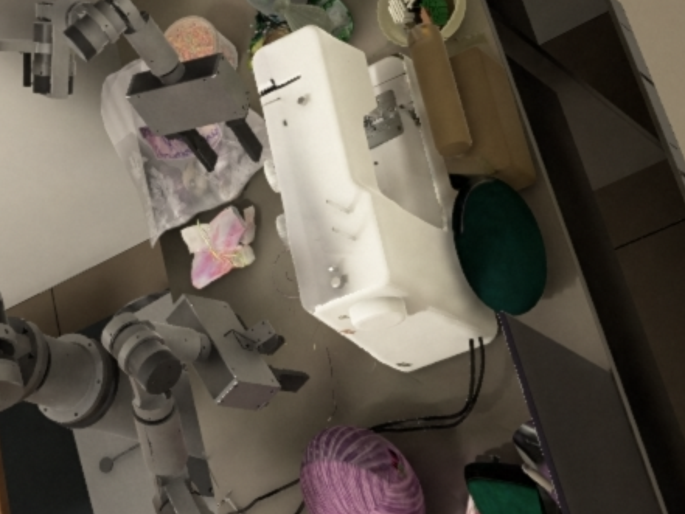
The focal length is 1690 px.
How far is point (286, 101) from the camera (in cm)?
208.5
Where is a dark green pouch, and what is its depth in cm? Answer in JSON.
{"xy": [522, 503], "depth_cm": 190.4}
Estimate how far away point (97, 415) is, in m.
2.534
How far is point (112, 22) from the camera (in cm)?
214.6
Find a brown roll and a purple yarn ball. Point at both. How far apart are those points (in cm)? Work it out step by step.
Brown roll: at (441, 107), depth: about 213.0 cm
Purple yarn ball: at (353, 500), depth: about 204.3 cm
Difference across the image: about 49.1 cm
Depth difference = 213.0 - 204.3 = 8.7 cm
Total distance = sqrt(difference across the image^2 + depth difference^2) = sqrt(49.1^2 + 8.7^2) = 49.9 cm
